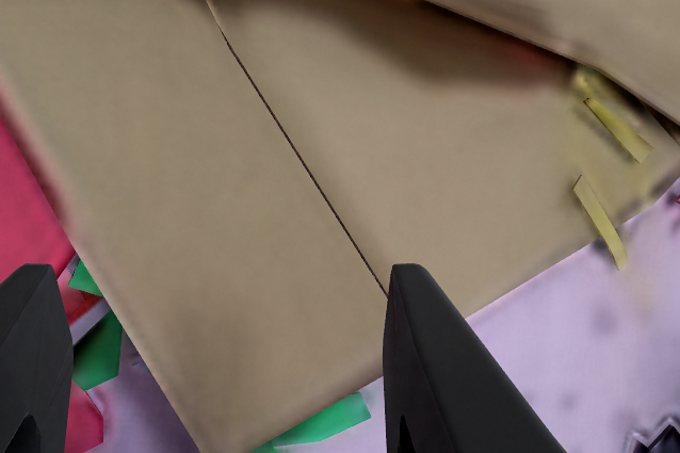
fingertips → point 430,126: 160 millimeters
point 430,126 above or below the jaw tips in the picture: above
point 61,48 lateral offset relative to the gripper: 44 millimeters left
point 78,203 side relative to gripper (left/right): left
